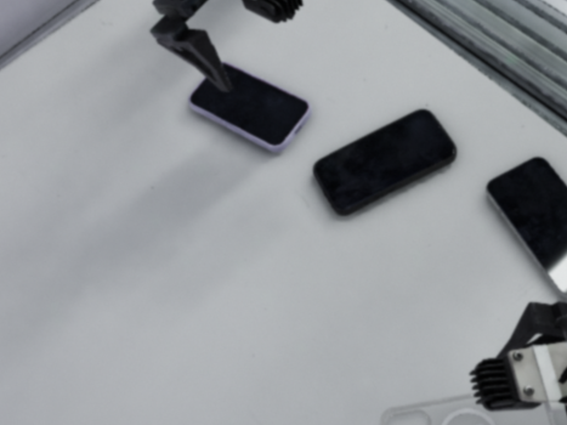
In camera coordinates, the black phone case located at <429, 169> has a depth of 85.1 cm.
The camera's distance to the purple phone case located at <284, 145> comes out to 91.0 cm.
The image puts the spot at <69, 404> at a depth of 82.5 cm.
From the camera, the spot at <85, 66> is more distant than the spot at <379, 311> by 25.0 cm.
